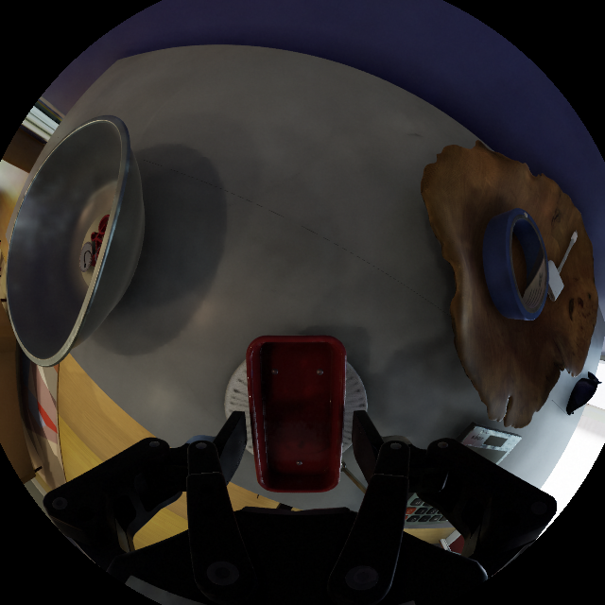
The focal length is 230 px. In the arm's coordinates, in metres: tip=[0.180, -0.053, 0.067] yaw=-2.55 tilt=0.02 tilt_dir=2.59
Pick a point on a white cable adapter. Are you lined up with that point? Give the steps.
White cable adapter: at (552, 293)
Spot straight below the gripper: (299, 421)
Offset right in the picture: about 0.272 m
Offset up in the picture: about 0.079 m
Picture right, in the arm's axes = (cos(yaw), sin(yaw)) = (cos(-2.55), sin(-2.55)) = (-0.830, -0.558)
Picture up, in the arm's axes = (-sin(yaw), cos(yaw)) = (0.558, -0.830)
Move = offset right * picture right + offset up * picture up = 0.272 * (-0.830, -0.558) + 0.079 * (0.558, -0.830) = (-0.182, -0.217) m
New position = tip + move = (0.180, -0.053) + (-0.182, -0.217) = (-0.002, -0.270) m
Distance to move = sqrt((-0.182)^2 + (-0.217)^2) = 0.283 m
Lined up (within 0.02 m)? 0.283 >= 0.02, so no
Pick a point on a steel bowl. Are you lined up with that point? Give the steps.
Steel bowl: at (46, 264)
Spot straight below the gripper: (299, 421)
Offset right in the picture: about -0.263 m
Offset up in the picture: about 0.110 m
Picture right, in the arm's axes = (cos(yaw), sin(yaw)) = (cos(-2.55), sin(-2.55)) = (-0.830, -0.558)
Picture up, in the arm's axes = (-sin(yaw), cos(yaw)) = (0.558, -0.830)
Move = offset right * picture right + offset up * picture up = -0.263 * (-0.830, -0.558) + 0.110 * (0.558, -0.830) = (0.280, 0.055) m
New position = tip + move = (0.180, -0.053) + (0.280, 0.055) = (0.460, 0.002) m
Distance to move = sqrt(0.280^2 + 0.055^2) = 0.285 m
Lined up (within 0.02 m)? 0.285 >= 0.02, so no
